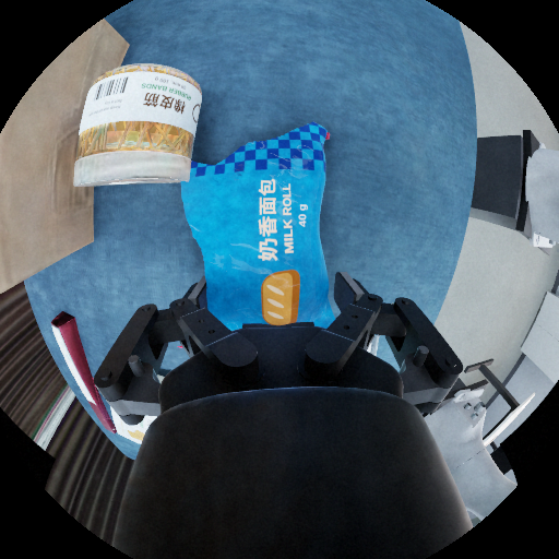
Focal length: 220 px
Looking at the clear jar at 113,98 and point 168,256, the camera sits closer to the clear jar at 113,98.
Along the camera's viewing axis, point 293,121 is 5 in out.
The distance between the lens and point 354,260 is 7 in.
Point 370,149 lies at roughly 6 in from the camera.
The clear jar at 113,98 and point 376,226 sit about 8 in from each other.
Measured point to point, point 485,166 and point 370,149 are 12 in apart.
